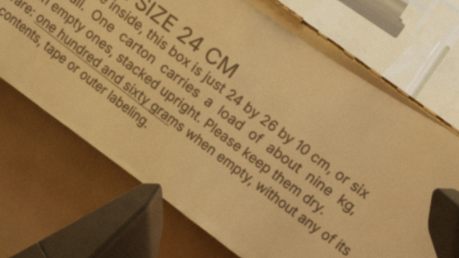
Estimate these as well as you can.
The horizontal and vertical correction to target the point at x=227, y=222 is 21 millimetres left and 53 millimetres down.
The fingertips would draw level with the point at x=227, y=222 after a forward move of 81 millimetres.
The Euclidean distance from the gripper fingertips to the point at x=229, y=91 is 99 millimetres.
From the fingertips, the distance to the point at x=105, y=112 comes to 123 millimetres.
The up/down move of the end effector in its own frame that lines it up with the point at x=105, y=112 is 12 millimetres down.
